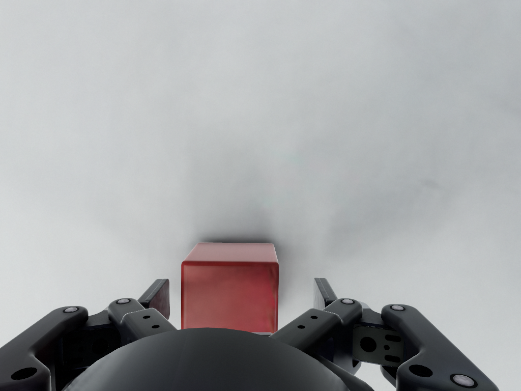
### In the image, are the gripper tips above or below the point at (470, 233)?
In the image, the gripper tips are below the point at (470, 233).

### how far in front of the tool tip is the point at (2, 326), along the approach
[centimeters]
About 2.6 cm.

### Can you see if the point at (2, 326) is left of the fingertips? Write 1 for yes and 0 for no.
1

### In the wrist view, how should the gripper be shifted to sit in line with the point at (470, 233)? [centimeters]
Approximately 14.7 cm right and 2.6 cm up.

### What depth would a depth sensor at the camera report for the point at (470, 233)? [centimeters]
Around 22.8 cm.

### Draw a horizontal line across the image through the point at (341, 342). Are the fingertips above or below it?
In the image, the fingertips are above the point at (341, 342).

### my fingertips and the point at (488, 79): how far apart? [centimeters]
20.0 cm, roughly.

